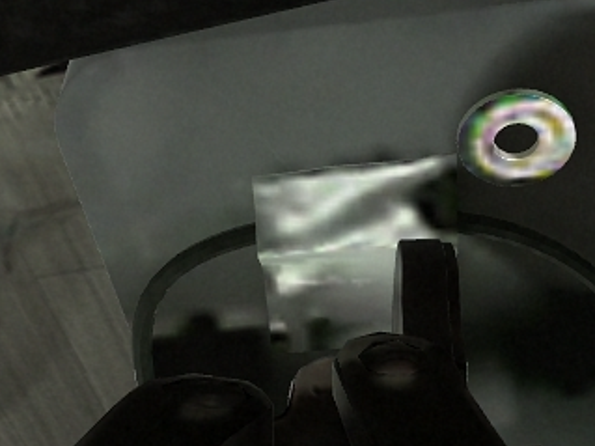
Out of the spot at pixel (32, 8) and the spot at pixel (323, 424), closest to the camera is the spot at pixel (323, 424).
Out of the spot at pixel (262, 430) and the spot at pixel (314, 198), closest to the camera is the spot at pixel (262, 430).
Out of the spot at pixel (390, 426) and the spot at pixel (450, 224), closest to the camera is the spot at pixel (390, 426).
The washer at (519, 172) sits 9.4 inches from the camera.
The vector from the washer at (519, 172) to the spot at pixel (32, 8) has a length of 4.2 inches.
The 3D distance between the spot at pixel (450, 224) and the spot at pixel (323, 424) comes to 4.7 inches.
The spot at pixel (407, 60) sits 8.8 inches from the camera.
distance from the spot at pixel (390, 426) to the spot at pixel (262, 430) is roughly 0.5 inches
